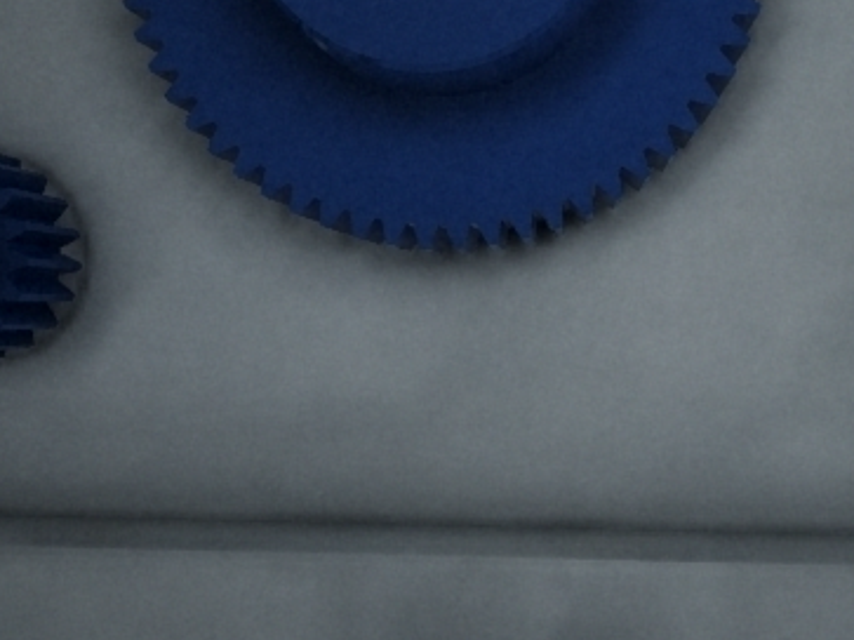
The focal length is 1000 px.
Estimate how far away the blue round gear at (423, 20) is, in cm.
9.7
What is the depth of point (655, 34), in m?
0.095
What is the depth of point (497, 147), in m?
0.096
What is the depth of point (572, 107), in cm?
9.5
